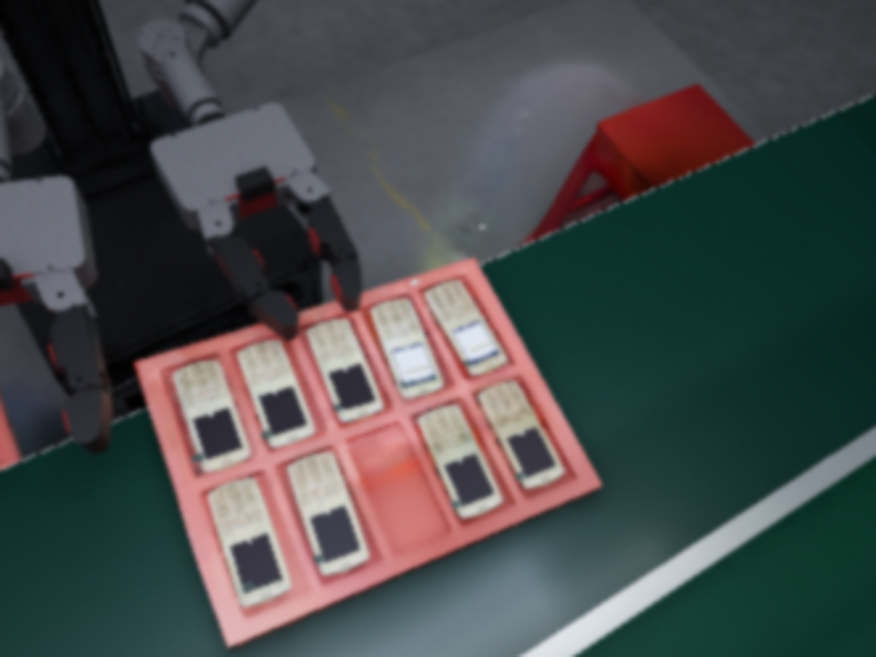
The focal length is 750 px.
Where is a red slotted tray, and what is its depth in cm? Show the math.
Pixel: (383, 444)
Endpoints: (179, 507), (530, 357)
Size in pixels = sqrt((530 - 179)^2 + (507 - 357)^2) = 382 px
Actual size: about 44.0 cm
Depth = focal length * actual size / size in pixels = 750 * 44.0 / 382 = 86.4 cm
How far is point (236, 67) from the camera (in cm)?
216.1
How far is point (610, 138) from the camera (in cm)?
160.6
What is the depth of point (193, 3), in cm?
103.6
